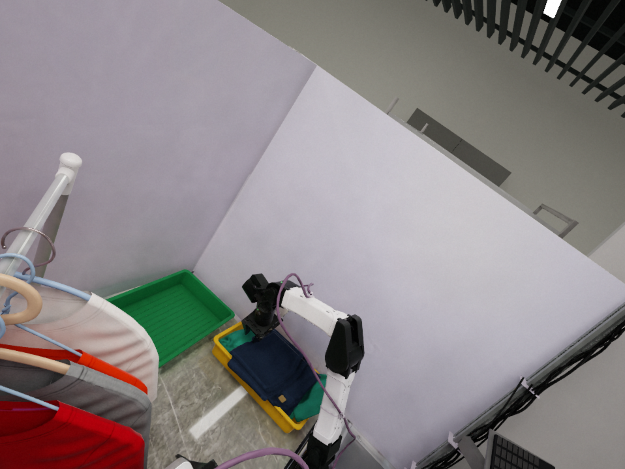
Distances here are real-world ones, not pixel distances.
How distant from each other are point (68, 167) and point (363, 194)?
0.77 m

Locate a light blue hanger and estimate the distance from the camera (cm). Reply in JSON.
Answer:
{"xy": [57, 284], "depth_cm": 47.9}

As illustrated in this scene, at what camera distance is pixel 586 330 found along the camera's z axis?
3.056 ft

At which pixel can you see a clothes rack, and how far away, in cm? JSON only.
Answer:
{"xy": [63, 185], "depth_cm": 54.1}

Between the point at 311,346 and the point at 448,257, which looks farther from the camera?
the point at 311,346

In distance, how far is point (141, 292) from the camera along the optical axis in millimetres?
1131

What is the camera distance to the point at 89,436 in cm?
44.6

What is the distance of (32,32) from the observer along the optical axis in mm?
548

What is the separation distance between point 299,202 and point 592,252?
0.88 meters

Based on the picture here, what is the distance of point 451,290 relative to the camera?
105.7cm

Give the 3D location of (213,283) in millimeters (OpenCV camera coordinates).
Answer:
(-393, 193, 1437)

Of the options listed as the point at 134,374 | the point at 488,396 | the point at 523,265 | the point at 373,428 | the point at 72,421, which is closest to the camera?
the point at 72,421

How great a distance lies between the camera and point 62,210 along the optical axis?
0.62 meters

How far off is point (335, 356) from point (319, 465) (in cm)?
29.2

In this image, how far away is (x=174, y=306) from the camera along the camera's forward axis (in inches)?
47.89

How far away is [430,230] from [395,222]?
0.10m

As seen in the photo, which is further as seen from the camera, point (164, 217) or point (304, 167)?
point (304, 167)

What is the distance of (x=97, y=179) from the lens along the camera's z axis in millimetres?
813

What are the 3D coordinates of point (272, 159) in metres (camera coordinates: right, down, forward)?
(-0.136, -0.254, 1.241)
